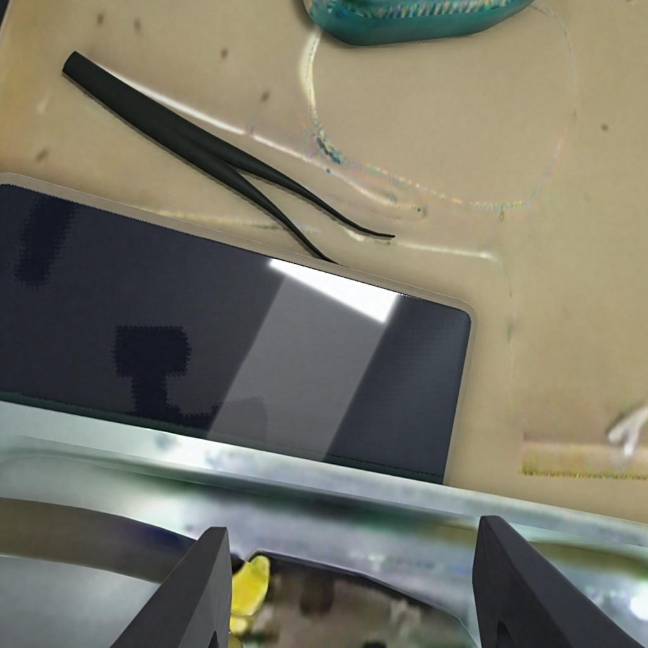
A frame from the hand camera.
[request] Nearest to the fingers out of the black tweezers and the spot at column 275, row 536?
[reply] The spot at column 275, row 536
[request] Along the approach direction, how far must the gripper still advance to reach the spot at column 58, row 243 in cm?
[reply] Approx. 10.7 centimetres
[request] I need to center on the spot at column 58, row 243. Shift left or right?
[reply] Left
[request] Find the offset of the spot at column 281, row 185 from the fingertip point, expressed in the gripper frame. [cm]
[reply] Left: 1.8 centimetres; up: 2.0 centimetres; forward: 13.8 centimetres
[request] Would you say the end effector should go up or down, in its camera view, to point directly at the spot at column 58, row 243?
[reply] Up
